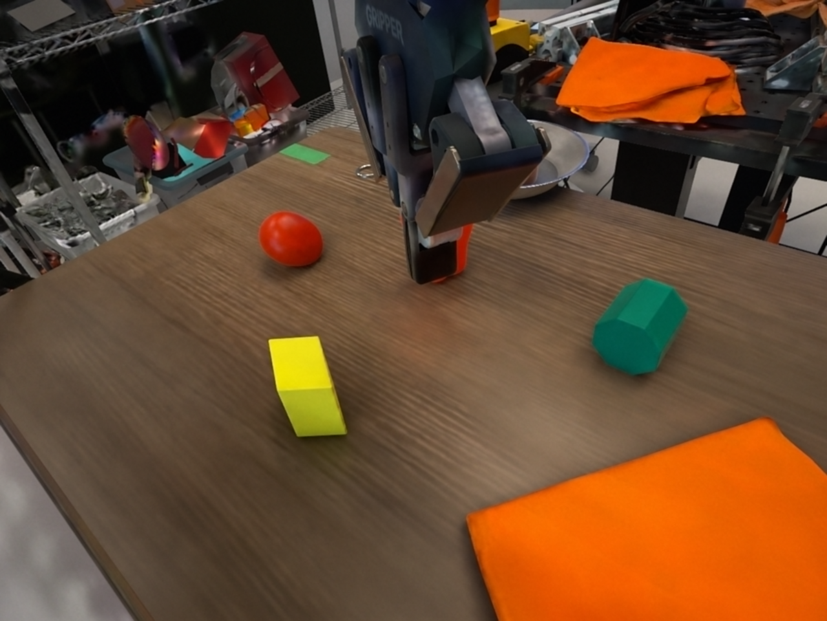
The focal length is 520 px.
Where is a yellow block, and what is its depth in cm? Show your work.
Position in the image: (310, 400)
Endpoints: (291, 338), (319, 435)
Apparent size = √((319 − 291)² + (435 − 338)²) = 101 px
Physical size ≈ 5.5 cm
Distance from the camera = focal length × physical size / apparent size = 520 × 5.5 / 101 = 28.3 cm
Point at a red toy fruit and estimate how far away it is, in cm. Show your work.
Position in the image: (295, 235)
Endpoints: (259, 238), (322, 238)
Apparent size = 322 − 259 = 63 px
Physical size ≈ 4.7 cm
Distance from the camera = focal length × physical size / apparent size = 520 × 4.7 / 63 = 38.8 cm
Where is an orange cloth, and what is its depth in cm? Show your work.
Position in the image: (656, 83)
Endpoints: (567, 74), (740, 102)
Apparent size = √((740 − 567)² + (102 − 74)²) = 175 px
Physical size ≈ 17.0 cm
Distance from the camera = focal length × physical size / apparent size = 520 × 17.0 / 175 = 50.5 cm
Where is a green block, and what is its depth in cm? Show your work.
Position in the image: (642, 323)
Endpoints: (613, 366), (664, 284)
Apparent size = √((664 − 613)² + (366 − 284)²) = 97 px
Physical size ≈ 5.4 cm
Distance from the camera = focal length × physical size / apparent size = 520 × 5.4 / 97 = 28.9 cm
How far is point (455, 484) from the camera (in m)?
0.26
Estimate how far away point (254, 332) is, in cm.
35.6
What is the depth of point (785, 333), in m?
0.31
